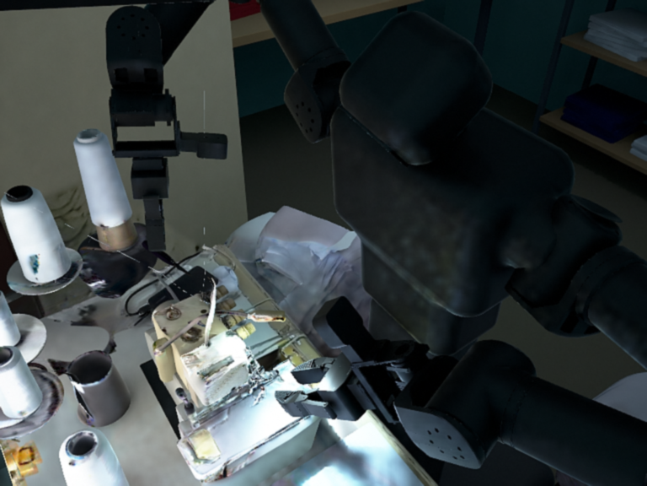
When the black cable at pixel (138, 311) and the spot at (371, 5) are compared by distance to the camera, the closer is the black cable at pixel (138, 311).
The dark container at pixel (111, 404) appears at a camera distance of 0.966 meters.
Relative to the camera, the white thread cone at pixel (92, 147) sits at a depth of 0.969 meters.
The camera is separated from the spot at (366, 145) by 0.834 meters.
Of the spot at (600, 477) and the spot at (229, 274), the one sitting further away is the spot at (229, 274).
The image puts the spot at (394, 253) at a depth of 0.892 meters.
